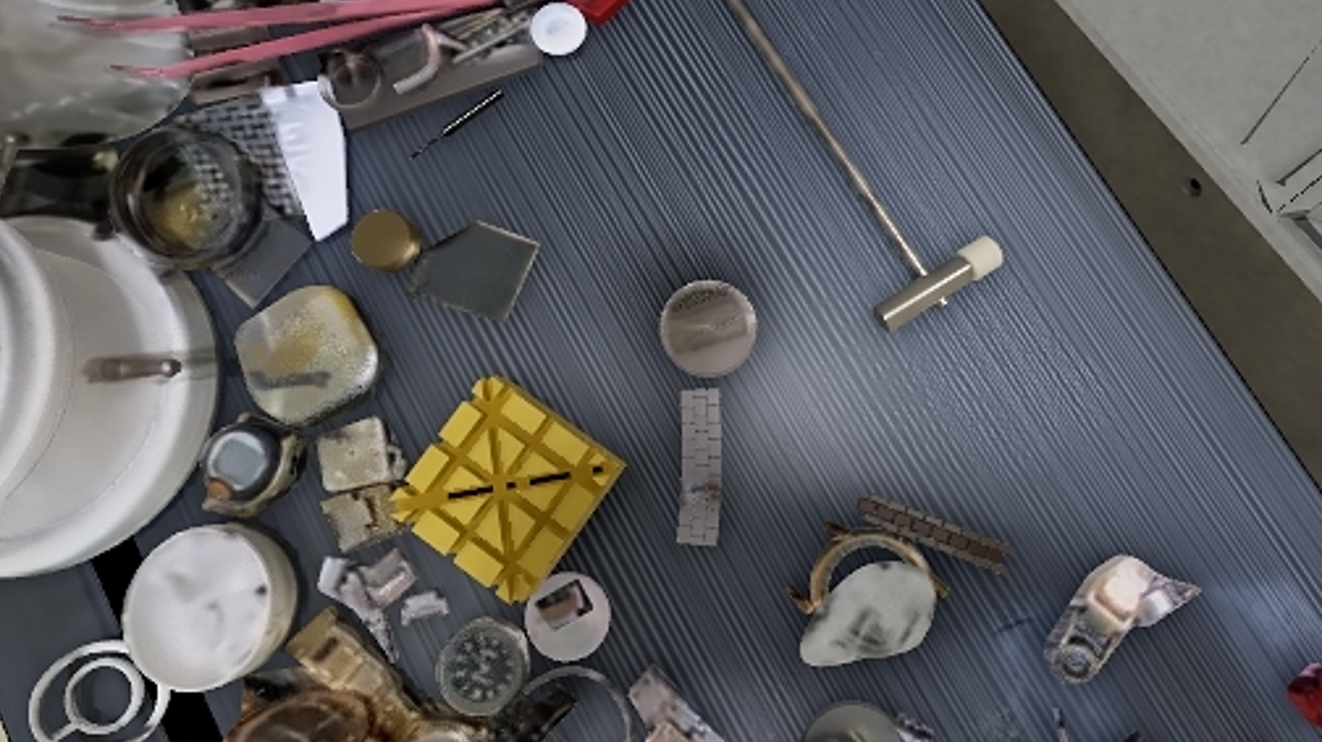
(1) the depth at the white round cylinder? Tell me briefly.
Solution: The white round cylinder sits about 19.5 cm away.
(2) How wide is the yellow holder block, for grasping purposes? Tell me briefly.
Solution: Close to 5.1 cm.
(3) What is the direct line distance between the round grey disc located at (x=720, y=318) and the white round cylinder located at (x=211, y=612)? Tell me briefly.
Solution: It's about 17.8 cm.
